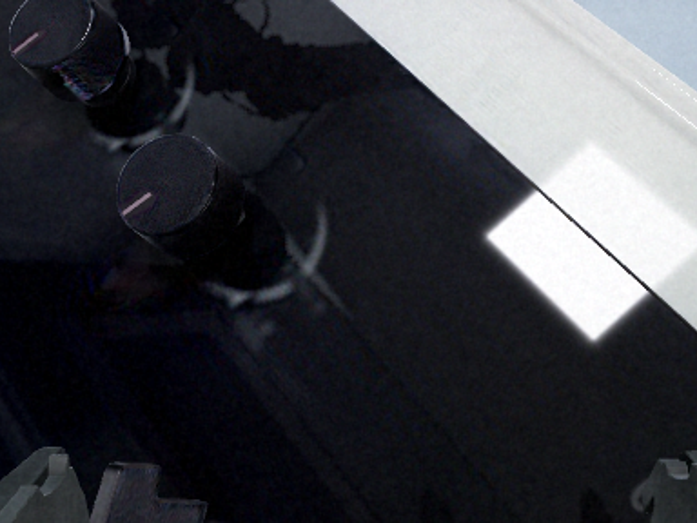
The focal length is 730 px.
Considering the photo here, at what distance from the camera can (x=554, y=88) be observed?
0.27 m

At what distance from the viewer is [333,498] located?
0.24 metres

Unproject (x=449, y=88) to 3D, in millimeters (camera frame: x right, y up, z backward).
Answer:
(39, 68, -285)

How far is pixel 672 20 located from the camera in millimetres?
1116

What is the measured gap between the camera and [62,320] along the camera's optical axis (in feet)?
0.94

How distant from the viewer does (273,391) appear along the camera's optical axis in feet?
0.84

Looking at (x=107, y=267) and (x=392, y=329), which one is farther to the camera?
(x=107, y=267)

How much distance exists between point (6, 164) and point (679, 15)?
108.4 centimetres

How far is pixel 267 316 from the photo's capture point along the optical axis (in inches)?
10.45

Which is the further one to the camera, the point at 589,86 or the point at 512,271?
the point at 589,86

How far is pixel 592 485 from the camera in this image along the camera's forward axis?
0.22 metres

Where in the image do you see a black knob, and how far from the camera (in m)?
(160, 186), 0.251 m

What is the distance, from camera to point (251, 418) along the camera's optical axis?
0.26 m

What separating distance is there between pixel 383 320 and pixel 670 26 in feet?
3.46

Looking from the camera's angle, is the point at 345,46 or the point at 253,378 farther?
the point at 345,46

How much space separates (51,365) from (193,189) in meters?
0.10

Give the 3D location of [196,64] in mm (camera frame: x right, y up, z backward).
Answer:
(-64, 83, -309)

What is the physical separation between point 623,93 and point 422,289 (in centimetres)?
10.4
